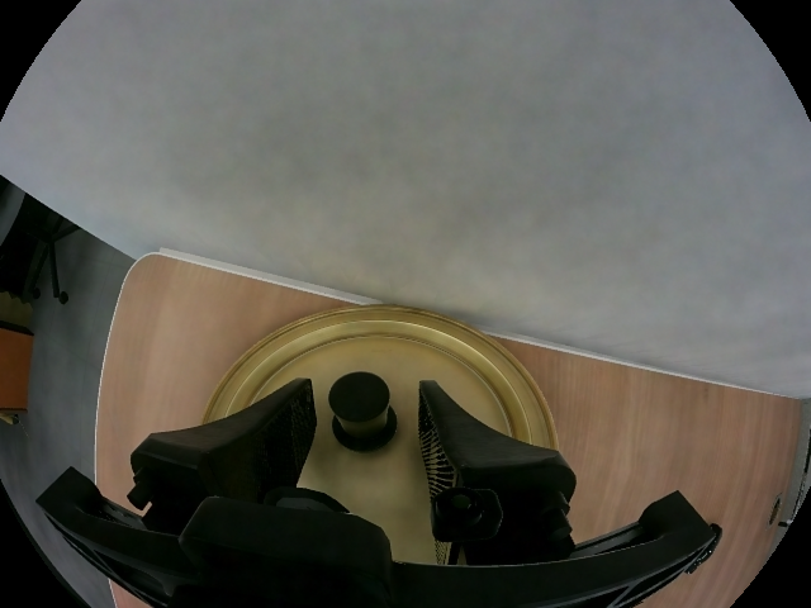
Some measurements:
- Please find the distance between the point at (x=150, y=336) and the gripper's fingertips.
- around 18.8 centimetres
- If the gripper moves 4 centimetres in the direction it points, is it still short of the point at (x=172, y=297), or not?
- yep
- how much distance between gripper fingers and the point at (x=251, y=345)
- around 10.7 centimetres
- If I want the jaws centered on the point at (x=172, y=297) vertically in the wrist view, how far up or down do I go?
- up by 2.6 centimetres
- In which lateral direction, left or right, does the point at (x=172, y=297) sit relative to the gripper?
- left
